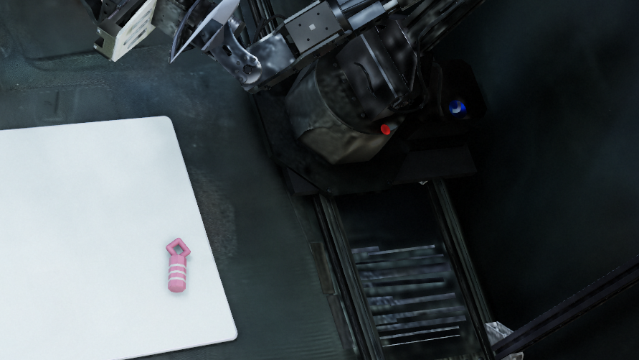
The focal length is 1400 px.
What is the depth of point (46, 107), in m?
1.564
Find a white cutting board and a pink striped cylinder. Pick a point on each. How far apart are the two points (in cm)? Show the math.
White cutting board: pixel (14, 228), depth ≈ 148.1 cm
Pink striped cylinder: pixel (180, 279), depth ≈ 151.5 cm
Gap across the image ≈ 18.3 cm
Depth gap = 151.5 - 148.1 = 3.4 cm
Straight-line distance = sqrt(gap across the image^2 + depth gap^2) = sqrt(18.3^2 + 3.4^2) = 18.6 cm
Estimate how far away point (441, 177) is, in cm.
172.6
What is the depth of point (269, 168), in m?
1.653
